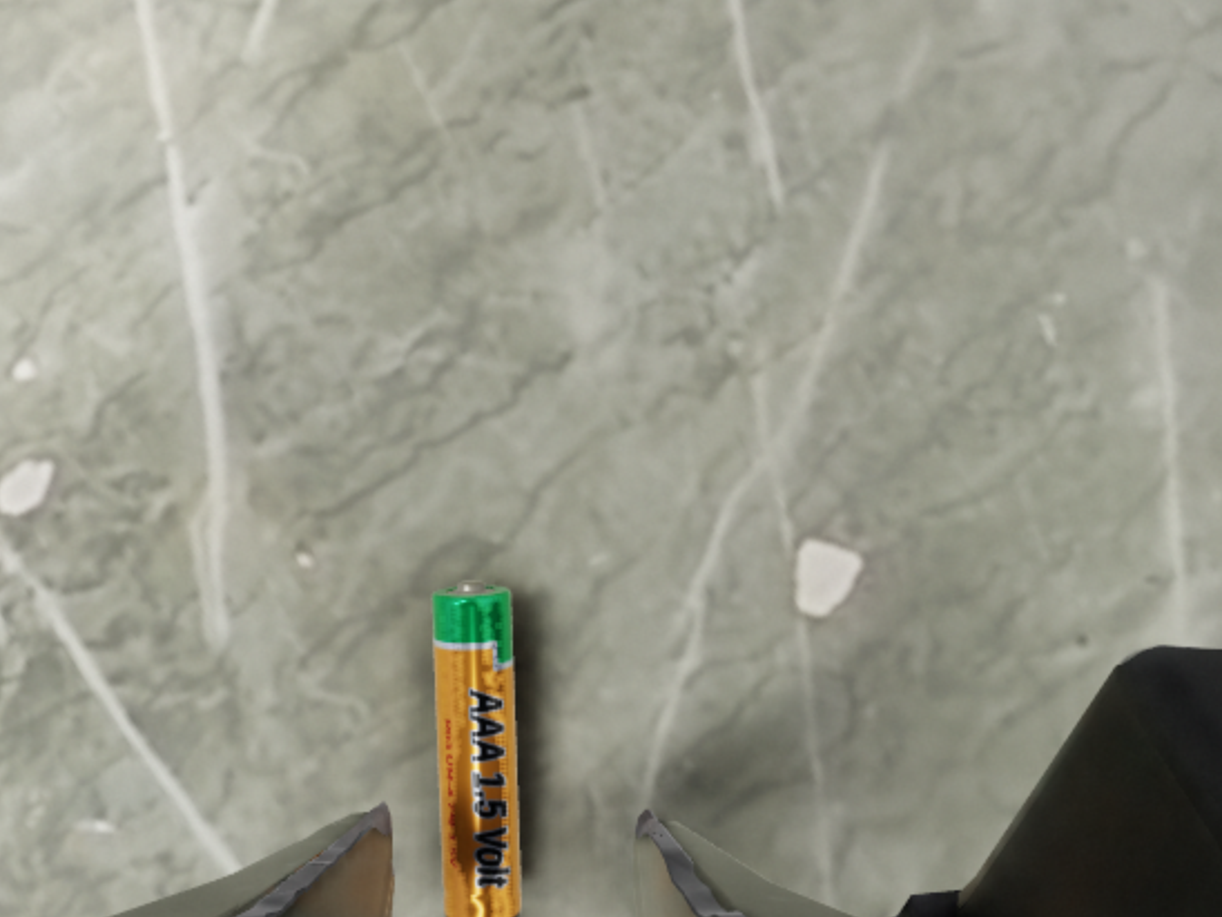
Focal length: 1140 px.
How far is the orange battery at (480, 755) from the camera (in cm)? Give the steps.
Actual size ~ 1.0 cm
Edges: (437, 757), (517, 754)
Size in pixels = sqrt((517 - 437)**2 + (757 - 754)**2) = 80 px
Distance = focal length * actual size / size in pixels = 1140 * 1.0 / 80 = 14.2 cm
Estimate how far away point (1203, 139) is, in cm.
15.0
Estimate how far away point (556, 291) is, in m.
0.150
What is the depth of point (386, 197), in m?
0.149
